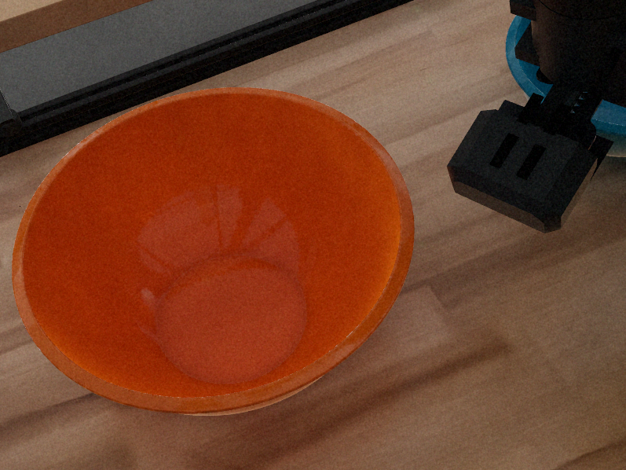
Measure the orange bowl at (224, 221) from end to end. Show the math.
Actual size ≈ 21.8 cm
Endpoints: (13, 251), (412, 251)
Apparent size = 412 - 13 = 399 px
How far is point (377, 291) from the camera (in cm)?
43.5
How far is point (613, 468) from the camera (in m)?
0.424
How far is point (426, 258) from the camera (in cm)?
51.6
